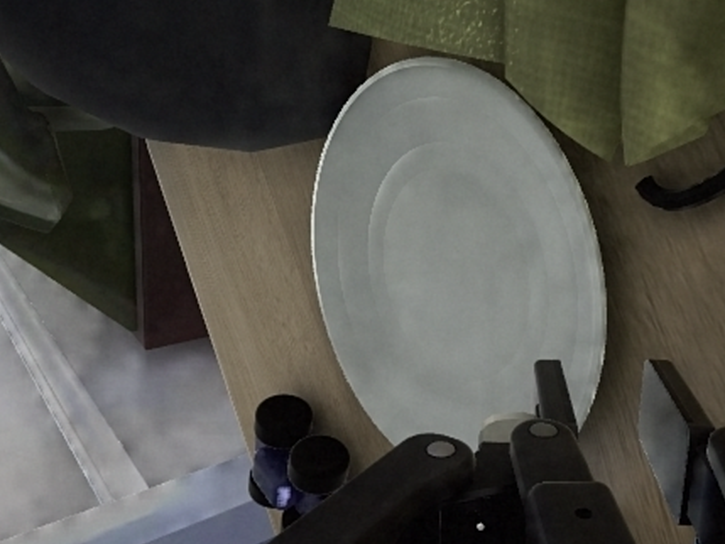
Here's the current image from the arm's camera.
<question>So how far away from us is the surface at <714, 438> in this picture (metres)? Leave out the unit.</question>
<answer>0.112</answer>
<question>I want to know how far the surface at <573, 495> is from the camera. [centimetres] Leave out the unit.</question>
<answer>9.1</answer>
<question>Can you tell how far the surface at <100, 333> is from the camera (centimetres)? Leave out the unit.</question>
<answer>121.8</answer>
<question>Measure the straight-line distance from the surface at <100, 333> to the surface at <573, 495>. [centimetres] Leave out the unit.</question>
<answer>122.1</answer>
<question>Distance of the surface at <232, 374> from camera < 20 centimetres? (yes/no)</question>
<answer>No.</answer>
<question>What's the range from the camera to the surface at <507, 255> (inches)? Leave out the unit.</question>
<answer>9.5</answer>
